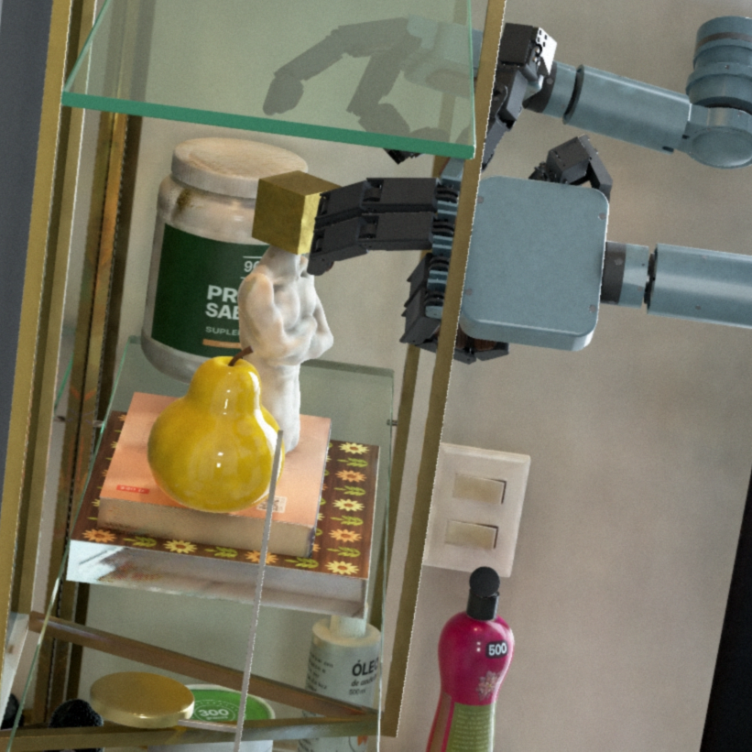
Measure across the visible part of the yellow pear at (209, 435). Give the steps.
Physical size ~ 9.8 cm
Edge pixels: (191, 379), (235, 511)
Size in pixels = sqrt((235 - 191)**2 + (511 - 379)**2) = 139 px
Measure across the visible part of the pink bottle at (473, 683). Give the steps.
Physical size ~ 5.1 cm
Edge pixels: (440, 679), (500, 687)
Size in pixels = sqrt((500 - 440)**2 + (687 - 679)**2) = 61 px
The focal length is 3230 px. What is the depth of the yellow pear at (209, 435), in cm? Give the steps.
Distance = focal length * physical size / size in pixels = 3230 * 9.8 / 139 = 227.7 cm
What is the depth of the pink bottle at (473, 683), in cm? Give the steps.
Distance = focal length * physical size / size in pixels = 3230 * 5.1 / 61 = 270.0 cm
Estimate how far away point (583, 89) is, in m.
2.458
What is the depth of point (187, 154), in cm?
266.2
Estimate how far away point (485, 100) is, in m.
2.016
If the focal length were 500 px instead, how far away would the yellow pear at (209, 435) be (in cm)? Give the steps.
Distance = focal length * physical size / size in pixels = 500 * 9.8 / 139 = 35.3 cm
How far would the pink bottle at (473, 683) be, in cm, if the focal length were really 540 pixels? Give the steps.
Distance = focal length * physical size / size in pixels = 540 * 5.1 / 61 = 45.1 cm
